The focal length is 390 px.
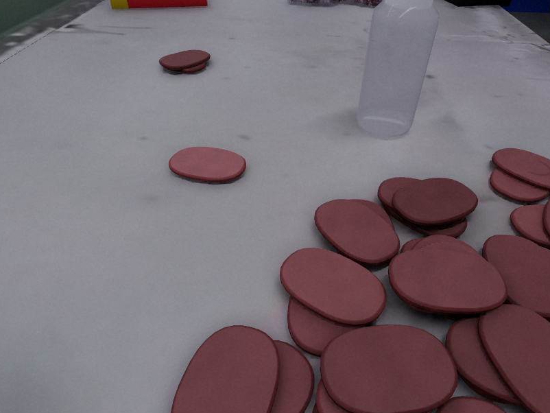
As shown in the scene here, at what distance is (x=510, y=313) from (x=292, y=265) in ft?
0.216

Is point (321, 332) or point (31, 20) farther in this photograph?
point (31, 20)

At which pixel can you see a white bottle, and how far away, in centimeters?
(411, 36), 16.6 centimeters

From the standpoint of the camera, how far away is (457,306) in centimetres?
10.8

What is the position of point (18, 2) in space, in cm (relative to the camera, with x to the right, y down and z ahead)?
(-24.9, -19.8, 39.3)

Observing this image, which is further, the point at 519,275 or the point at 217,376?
the point at 519,275

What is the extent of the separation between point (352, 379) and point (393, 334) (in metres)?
0.018

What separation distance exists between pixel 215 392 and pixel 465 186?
0.400ft

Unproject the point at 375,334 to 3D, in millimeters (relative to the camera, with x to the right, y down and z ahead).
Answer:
(28, 35, 104)

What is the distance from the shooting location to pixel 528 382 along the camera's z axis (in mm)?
93

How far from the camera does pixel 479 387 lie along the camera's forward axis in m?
0.096

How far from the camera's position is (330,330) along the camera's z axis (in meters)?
0.111

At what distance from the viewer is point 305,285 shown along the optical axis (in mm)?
120

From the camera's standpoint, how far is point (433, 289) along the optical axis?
0.368 feet

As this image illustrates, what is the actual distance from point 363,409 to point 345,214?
0.073 m

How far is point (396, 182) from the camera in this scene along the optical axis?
16.1 centimetres

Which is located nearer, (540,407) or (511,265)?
(540,407)

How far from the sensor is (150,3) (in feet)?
1.244
